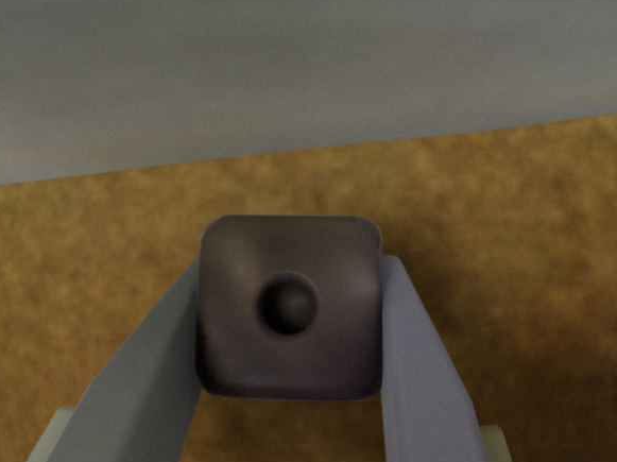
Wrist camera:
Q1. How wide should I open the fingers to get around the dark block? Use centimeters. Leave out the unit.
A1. 3.4

